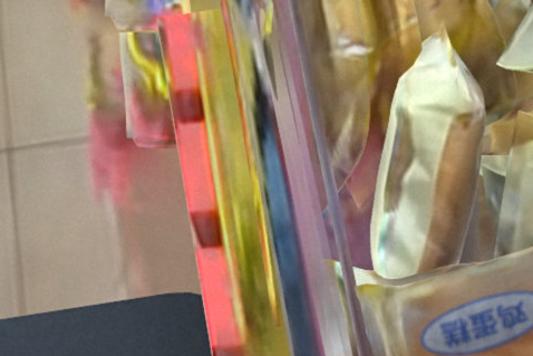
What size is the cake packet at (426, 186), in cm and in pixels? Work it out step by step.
Real size ≈ 11.8 cm
Opposite edges: (408, 275), (454, 49)
Size in the image = √((454 − 408)² + (275 − 49)²) = 231 px
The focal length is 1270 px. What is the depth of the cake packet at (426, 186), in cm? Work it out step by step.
Distance = focal length × real size ÷ size in the image = 1270 × 11.8 ÷ 231 = 64.9 cm
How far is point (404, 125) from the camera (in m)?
0.635
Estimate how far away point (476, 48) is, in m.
0.654
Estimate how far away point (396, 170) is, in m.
0.644
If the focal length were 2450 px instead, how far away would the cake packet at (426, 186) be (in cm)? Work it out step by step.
Distance = focal length × real size ÷ size in the image = 2450 × 11.8 ÷ 231 = 125.2 cm
